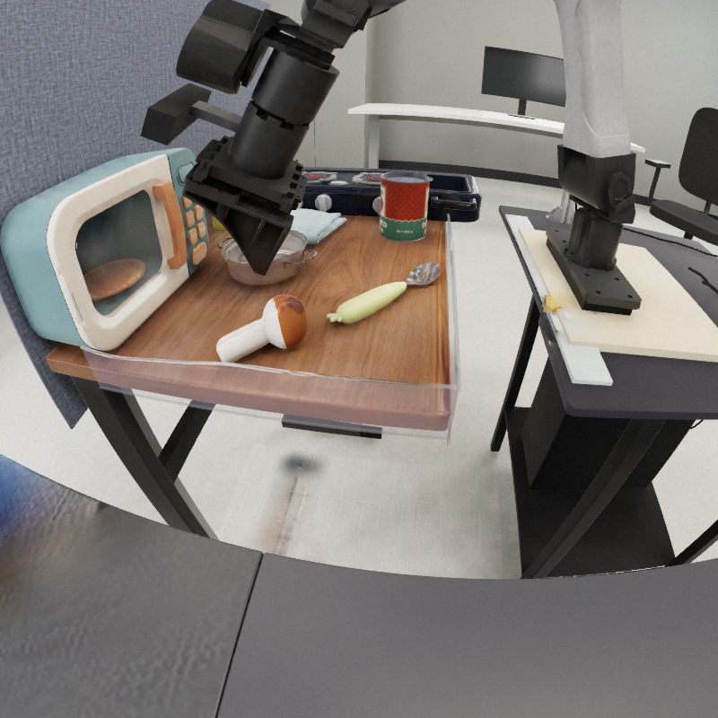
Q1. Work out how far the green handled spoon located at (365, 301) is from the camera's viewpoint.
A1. 0.37 m

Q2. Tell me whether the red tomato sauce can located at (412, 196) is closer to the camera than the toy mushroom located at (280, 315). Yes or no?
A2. no

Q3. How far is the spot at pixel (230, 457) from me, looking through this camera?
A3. 1.08 m

